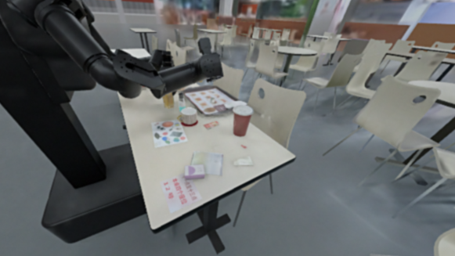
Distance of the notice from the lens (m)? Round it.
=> 0.51
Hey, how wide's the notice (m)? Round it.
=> 0.10
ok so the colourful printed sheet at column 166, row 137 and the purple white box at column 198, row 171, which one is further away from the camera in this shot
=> colourful printed sheet
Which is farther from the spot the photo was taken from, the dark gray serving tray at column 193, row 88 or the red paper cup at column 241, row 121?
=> dark gray serving tray
